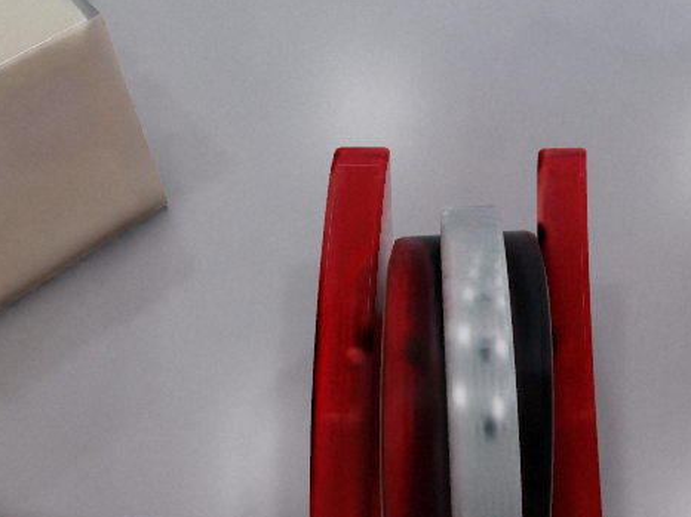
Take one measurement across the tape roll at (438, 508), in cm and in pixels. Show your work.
Actual span ~ 3.0 cm
Edges: (379, 442), (553, 442)
Span in pixels = 553 - 379 = 174 px
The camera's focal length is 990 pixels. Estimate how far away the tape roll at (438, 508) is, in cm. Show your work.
Depth = focal length * actual span / span in pixels = 990 * 3.0 / 174 = 17.1 cm
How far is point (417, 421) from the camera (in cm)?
17.2
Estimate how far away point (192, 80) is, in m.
0.36
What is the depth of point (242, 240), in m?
0.32
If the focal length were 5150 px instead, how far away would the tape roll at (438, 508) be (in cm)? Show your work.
Depth = focal length * actual span / span in pixels = 5150 * 3.0 / 174 = 88.8 cm
